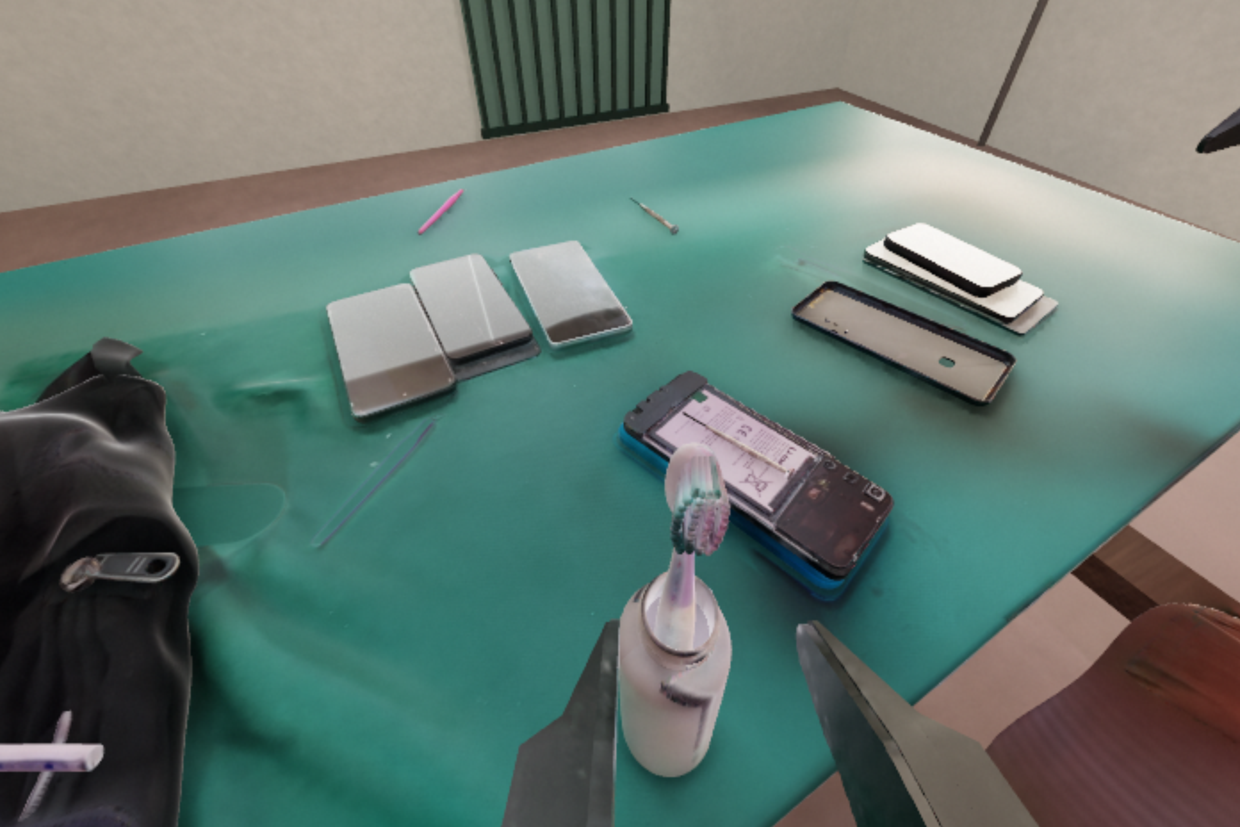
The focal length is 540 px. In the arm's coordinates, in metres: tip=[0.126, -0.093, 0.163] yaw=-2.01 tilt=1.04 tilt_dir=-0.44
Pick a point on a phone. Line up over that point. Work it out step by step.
Phone: at (391, 328)
Spot straight below the gripper: (663, 812)
Error right in the picture ≈ -0.220 m
Error up in the picture ≈ 0.320 m
Picture right, in the arm's axes = (cos(yaw), sin(yaw)) = (cos(-2.01), sin(-2.01)) = (-0.425, -0.905)
Picture up, in the arm's axes = (-sin(yaw), cos(yaw)) = (0.905, -0.425)
Move = error right × picture right + error up × picture up = -0.220 × (-0.425, -0.905) + 0.320 × (0.905, -0.425) = (0.383, 0.063) m
Target = tip + move = (0.126, -0.093) + (0.383, 0.063) = (0.509, -0.030) m
Distance to move = √(0.383² + 0.063²) = 0.388 m
Lined up already (within 0.02 m)? 0.388 ≥ 0.02, so no
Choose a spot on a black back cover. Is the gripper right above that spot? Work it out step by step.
Black back cover: at (897, 344)
Spot straight below the gripper: (663, 812)
Error right in the picture ≈ 0.215 m
Error up in the picture ≈ 0.314 m
Picture right, in the arm's axes = (cos(yaw), sin(yaw)) = (cos(-2.01), sin(-2.01)) = (-0.425, -0.905)
Picture up, in the arm's axes = (-sin(yaw), cos(yaw)) = (0.905, -0.425)
Move = error right × picture right + error up × picture up = 0.215 × (-0.425, -0.905) + 0.314 × (0.905, -0.425) = (0.193, -0.328) m
Target = tip + move = (0.126, -0.093) + (0.193, -0.328) = (0.319, -0.421) m
Distance to move = √(0.193² + (-0.328)²) = 0.381 m
Lined up (within 0.02 m)? 0.381 ≥ 0.02, so no
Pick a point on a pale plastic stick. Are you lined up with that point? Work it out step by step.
Pale plastic stick: at (11, 758)
Spot straight below the gripper: (663, 812)
Error right in the picture ≈ -0.222 m
Error up in the picture ≈ 0.002 m
Picture right, in the arm's axes = (cos(yaw), sin(yaw)) = (cos(-2.01), sin(-2.01)) = (-0.425, -0.905)
Picture up, in the arm's axes = (-sin(yaw), cos(yaw)) = (0.905, -0.425)
Move = error right × picture right + error up × picture up = -0.222 × (-0.425, -0.905) + 0.002 × (0.905, -0.425) = (0.096, 0.200) m
Target = tip + move = (0.126, -0.093) + (0.096, 0.200) = (0.222, 0.107) m
Distance to move = √(0.096² + 0.200²) = 0.222 m
Lined up (within 0.02 m)? 0.222 ≥ 0.02, so no
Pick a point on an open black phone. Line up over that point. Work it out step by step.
Open black phone: at (816, 519)
Spot straight below the gripper: (663, 812)
Error right in the picture ≈ 0.094 m
Error up in the picture ≈ 0.130 m
Picture right, in the arm's axes = (cos(yaw), sin(yaw)) = (cos(-2.01), sin(-2.01)) = (-0.425, -0.905)
Picture up, in the arm's axes = (-sin(yaw), cos(yaw)) = (0.905, -0.425)
Move = error right × picture right + error up × picture up = 0.094 × (-0.425, -0.905) + 0.130 × (0.905, -0.425) = (0.078, -0.140) m
Target = tip + move = (0.126, -0.093) + (0.078, -0.140) = (0.204, -0.233) m
Distance to move = √(0.078² + (-0.140)²) = 0.160 m
Lined up already (within 0.02 m)? 0.160 ≥ 0.02, so no
